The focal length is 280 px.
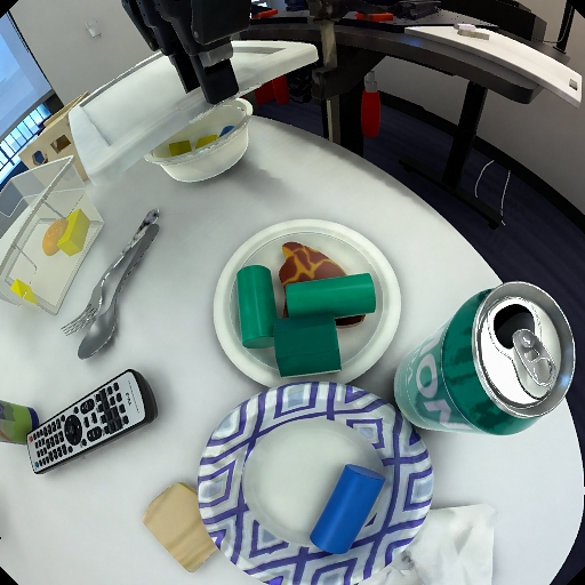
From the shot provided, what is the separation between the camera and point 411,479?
0.132 m

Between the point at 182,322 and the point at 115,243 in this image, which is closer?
the point at 182,322

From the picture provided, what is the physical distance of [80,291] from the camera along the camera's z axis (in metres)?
0.280

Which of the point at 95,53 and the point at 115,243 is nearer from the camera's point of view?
the point at 115,243

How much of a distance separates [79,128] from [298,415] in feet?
1.086

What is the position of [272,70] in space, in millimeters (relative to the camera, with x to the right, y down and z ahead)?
(-14, -158, 151)

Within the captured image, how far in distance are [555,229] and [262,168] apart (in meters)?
1.676

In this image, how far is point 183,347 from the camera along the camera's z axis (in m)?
0.227

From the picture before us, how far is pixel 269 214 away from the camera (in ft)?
0.917

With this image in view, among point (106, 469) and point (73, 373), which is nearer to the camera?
point (106, 469)

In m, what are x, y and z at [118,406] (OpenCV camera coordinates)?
(-0.147, 0.096, 0.188)

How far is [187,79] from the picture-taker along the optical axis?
0.138m

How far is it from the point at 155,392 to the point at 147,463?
0.066m

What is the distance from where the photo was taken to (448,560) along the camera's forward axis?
103mm

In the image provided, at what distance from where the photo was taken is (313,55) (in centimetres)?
16.1

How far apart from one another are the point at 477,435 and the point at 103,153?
33.0 centimetres

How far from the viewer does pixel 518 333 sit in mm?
80
